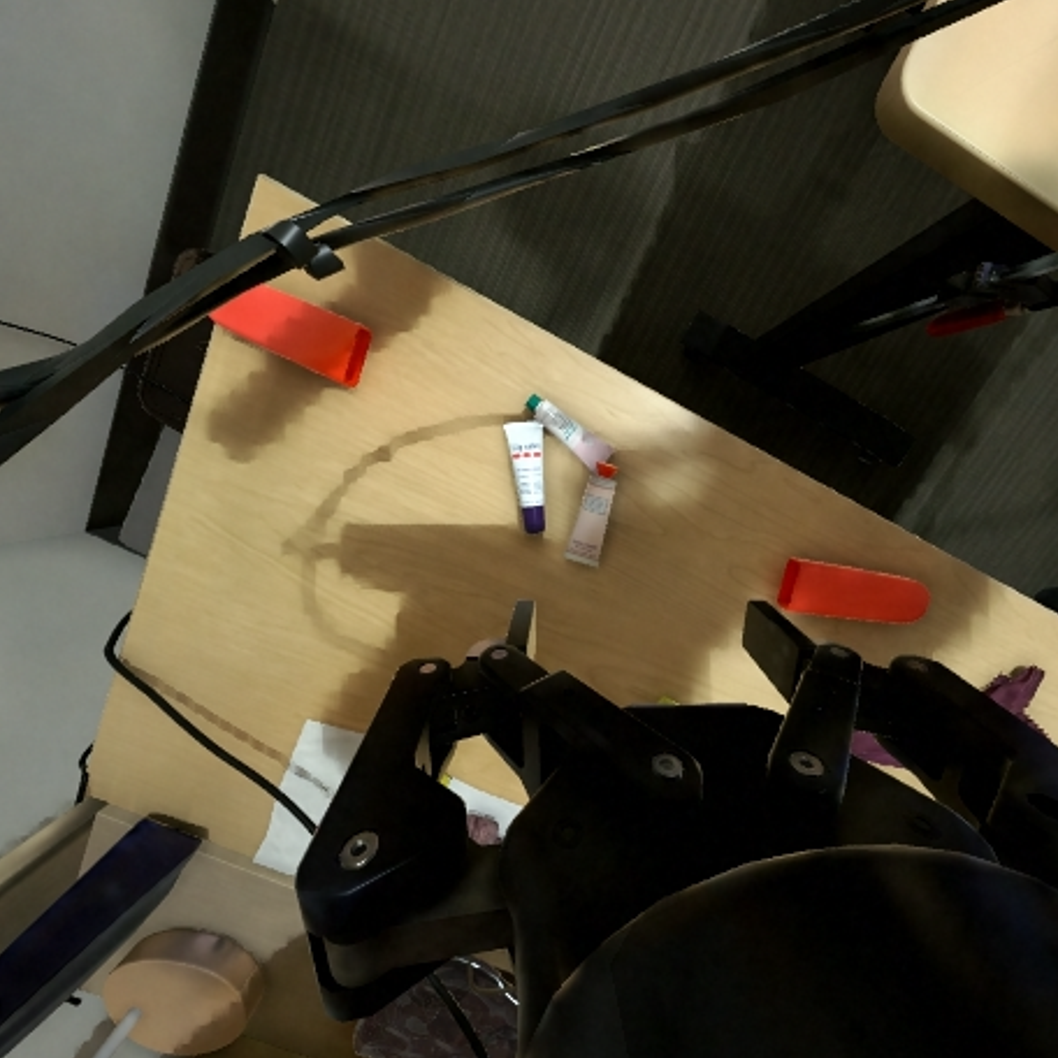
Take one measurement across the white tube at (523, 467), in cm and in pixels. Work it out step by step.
Physical size ≈ 6.2 cm
Edges: (523, 422), (523, 505)
Size in pixels = 505 − 422 = 83 px
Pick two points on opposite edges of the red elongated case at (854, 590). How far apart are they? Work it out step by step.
Physical size ≈ 4.1 cm
Edges: (850, 619), (858, 568)
Size in pixels = √((858 − 850)² + (619 − 568)²) = 52 px
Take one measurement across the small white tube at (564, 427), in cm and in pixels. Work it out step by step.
Physical size ≈ 7.1 cm
Edges: (530, 397), (604, 461)
Size in pixels = √((604 − 530)² + (461 − 397)²) = 98 px
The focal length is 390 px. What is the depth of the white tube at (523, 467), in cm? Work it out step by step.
Depth = focal length × physical size ÷ size in pixels = 390 × 6.2 ÷ 83 = 29.1 cm
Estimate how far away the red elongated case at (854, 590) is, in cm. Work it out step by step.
Depth = focal length × physical size ÷ size in pixels = 390 × 4.1 ÷ 52 = 30.7 cm
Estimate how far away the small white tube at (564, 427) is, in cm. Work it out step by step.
Depth = focal length × physical size ÷ size in pixels = 390 × 7.1 ÷ 98 = 28.3 cm
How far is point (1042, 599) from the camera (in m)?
1.119
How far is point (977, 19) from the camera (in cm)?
23.9
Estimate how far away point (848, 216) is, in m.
0.928
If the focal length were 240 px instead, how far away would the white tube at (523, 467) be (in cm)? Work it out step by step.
Depth = focal length × physical size ÷ size in pixels = 240 × 6.2 ÷ 83 = 17.9 cm
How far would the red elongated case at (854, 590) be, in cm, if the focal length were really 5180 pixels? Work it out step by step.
Depth = focal length × physical size ÷ size in pixels = 5180 × 4.1 ÷ 52 = 408.4 cm
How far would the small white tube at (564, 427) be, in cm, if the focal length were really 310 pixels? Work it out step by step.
Depth = focal length × physical size ÷ size in pixels = 310 × 7.1 ÷ 98 = 22.5 cm
